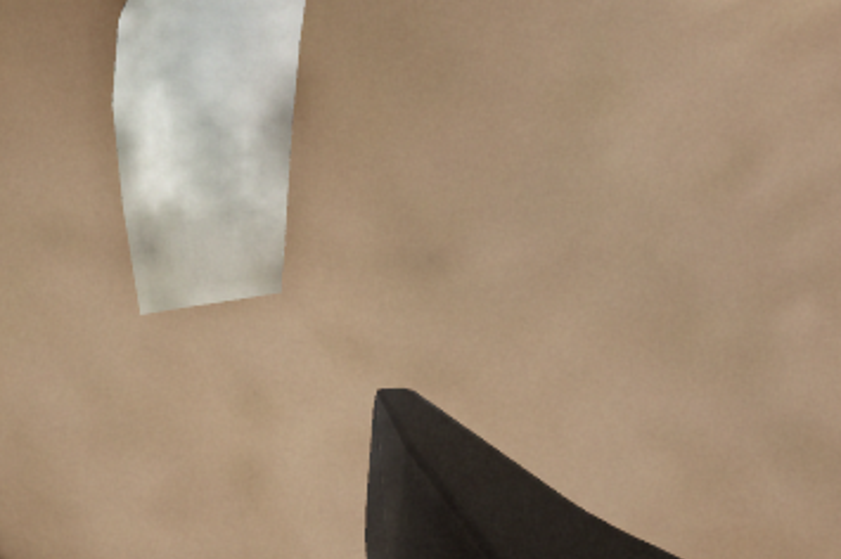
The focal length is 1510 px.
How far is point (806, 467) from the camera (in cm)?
19.1
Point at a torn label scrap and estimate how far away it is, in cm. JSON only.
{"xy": [221, 36], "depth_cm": 16.0}
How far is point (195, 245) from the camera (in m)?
0.173
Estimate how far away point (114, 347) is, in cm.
18.2
